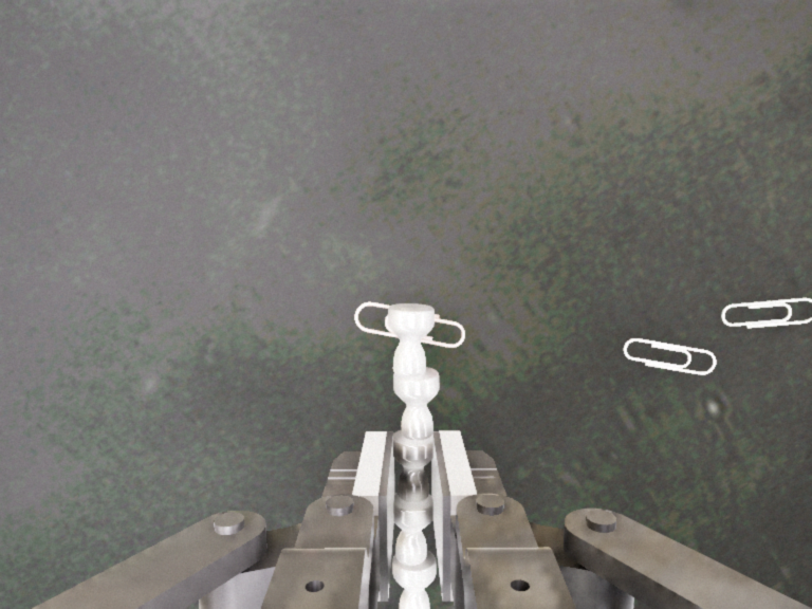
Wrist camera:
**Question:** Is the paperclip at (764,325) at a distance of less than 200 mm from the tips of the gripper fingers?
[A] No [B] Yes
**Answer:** [B]

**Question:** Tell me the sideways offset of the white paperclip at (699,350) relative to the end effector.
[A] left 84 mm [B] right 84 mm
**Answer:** [B]

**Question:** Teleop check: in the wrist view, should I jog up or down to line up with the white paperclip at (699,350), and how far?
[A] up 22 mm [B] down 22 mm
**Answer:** [A]

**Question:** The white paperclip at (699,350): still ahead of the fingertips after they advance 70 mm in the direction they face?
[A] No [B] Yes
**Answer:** [A]

